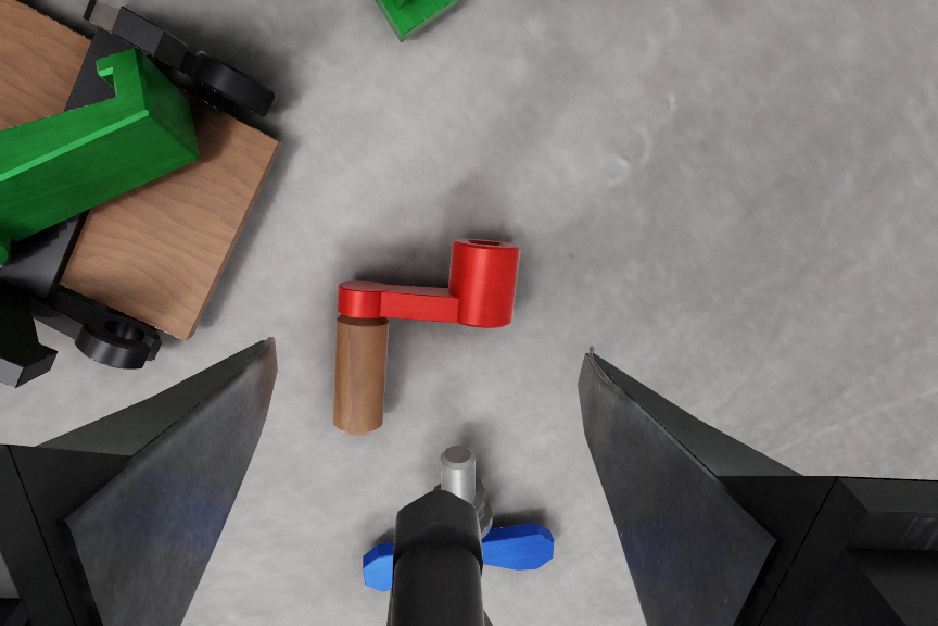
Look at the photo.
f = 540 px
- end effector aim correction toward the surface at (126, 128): 7.1cm to the left, then 5.5cm up
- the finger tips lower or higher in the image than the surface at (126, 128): lower
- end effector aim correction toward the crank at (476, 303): 1.4cm to the right, then 0.1cm up
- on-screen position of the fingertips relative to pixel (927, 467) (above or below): above
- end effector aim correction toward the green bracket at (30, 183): 9.6cm to the left, then 4.3cm up
